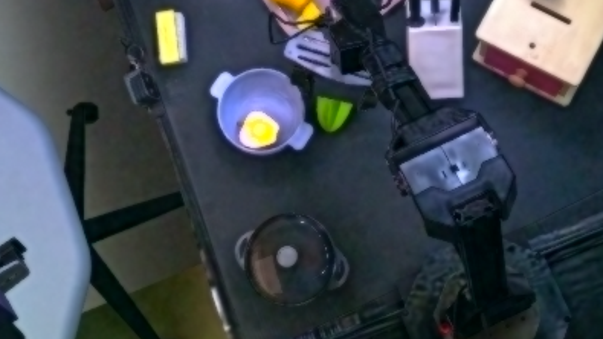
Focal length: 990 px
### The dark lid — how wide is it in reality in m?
0.12

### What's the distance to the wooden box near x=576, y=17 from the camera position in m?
1.30

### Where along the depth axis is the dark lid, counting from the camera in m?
1.27

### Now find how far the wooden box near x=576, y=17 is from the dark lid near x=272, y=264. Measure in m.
0.51

